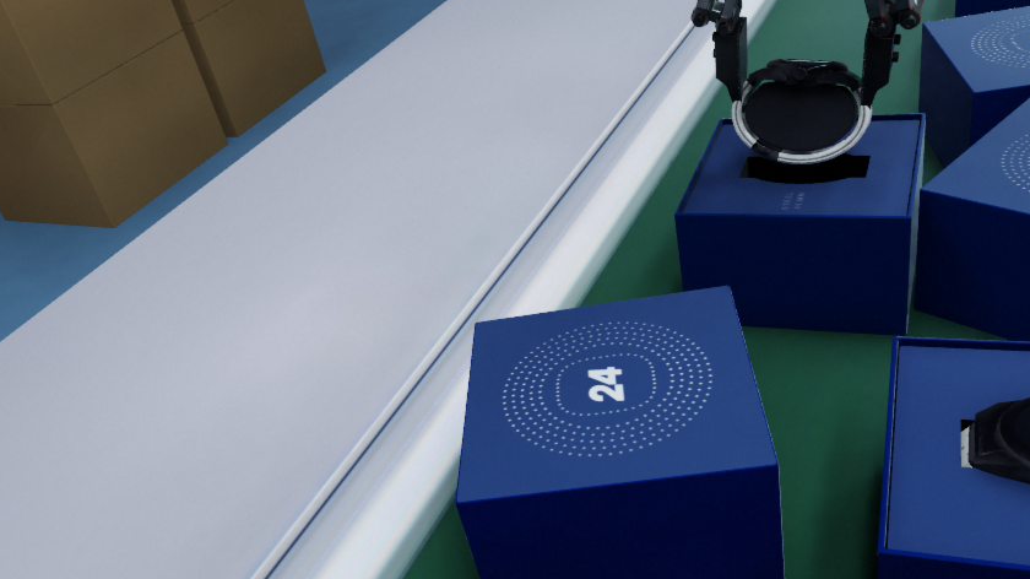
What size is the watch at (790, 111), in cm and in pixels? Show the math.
Physical size ~ 7.3 cm
Edge pixels: (732, 111), (871, 111)
Size in pixels = 871 - 732 = 139 px
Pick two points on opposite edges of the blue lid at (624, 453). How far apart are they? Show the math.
Physical size ~ 12.5 cm
Edge pixels: (458, 470), (772, 439)
Size in pixels = sqrt((772 - 458)**2 + (470 - 439)**2) = 316 px
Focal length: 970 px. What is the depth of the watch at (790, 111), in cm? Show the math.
Distance = focal length * physical size / size in pixels = 970 * 7.3 / 139 = 50.9 cm
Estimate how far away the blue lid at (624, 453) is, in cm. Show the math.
Distance = focal length * physical size / size in pixels = 970 * 12.5 / 316 = 38.4 cm
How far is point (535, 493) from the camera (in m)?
0.376
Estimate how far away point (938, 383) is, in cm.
38.8
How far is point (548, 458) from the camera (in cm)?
39.1
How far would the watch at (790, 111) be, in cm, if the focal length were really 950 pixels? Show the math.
Distance = focal length * physical size / size in pixels = 950 * 7.3 / 139 = 49.9 cm
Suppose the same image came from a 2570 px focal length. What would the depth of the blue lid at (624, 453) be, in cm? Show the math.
Distance = focal length * physical size / size in pixels = 2570 * 12.5 / 316 = 101.7 cm
